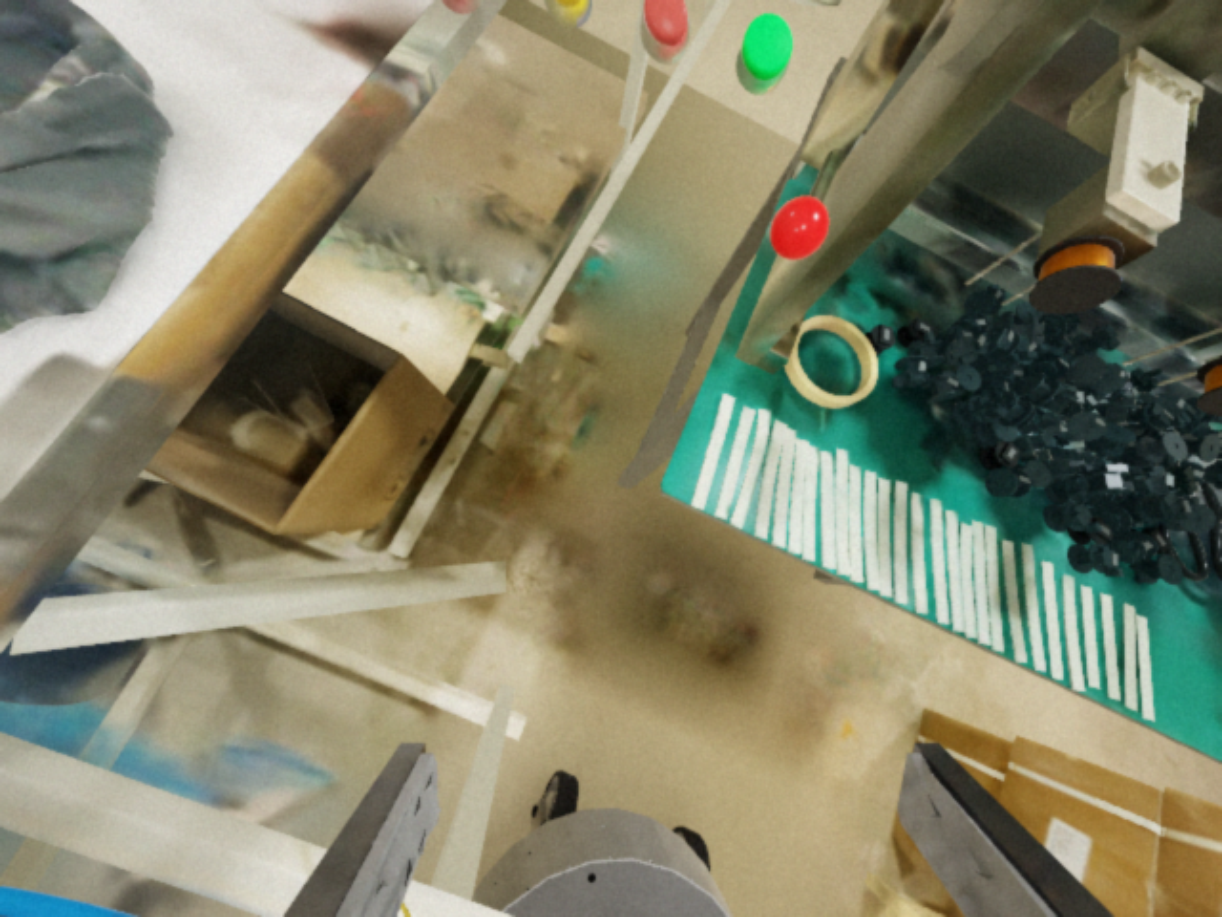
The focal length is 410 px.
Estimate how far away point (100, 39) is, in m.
0.24
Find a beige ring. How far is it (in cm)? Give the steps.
Pixel: (860, 342)
Edges: (794, 343), (874, 383)
Span in the image = sqrt((874 - 794)**2 + (383 - 343)**2) = 89 px
True span ~ 9.6 cm
Distance from the camera = focal length * true span / span in the image = 410 * 9.6 / 89 = 44.2 cm
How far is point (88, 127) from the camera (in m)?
0.23
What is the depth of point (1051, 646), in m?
0.41
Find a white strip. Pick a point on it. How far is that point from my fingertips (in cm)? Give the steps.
Where the fingertips would meet: at (669, 783), depth ~ 7.6 cm
White strip: at (1106, 606), depth ~ 43.1 cm
Ahead = object depth - fingertip depth = 43.1 - 7.6 = 35.5 cm
Right of the fingertips ~ 51.0 cm
Down from the fingertips ~ 9.5 cm
Total distance = sqrt(ahead**2 + right**2 + down**2) = sqrt(35.5**2 + 51.0**2 + 9.5**2) = 62.9 cm
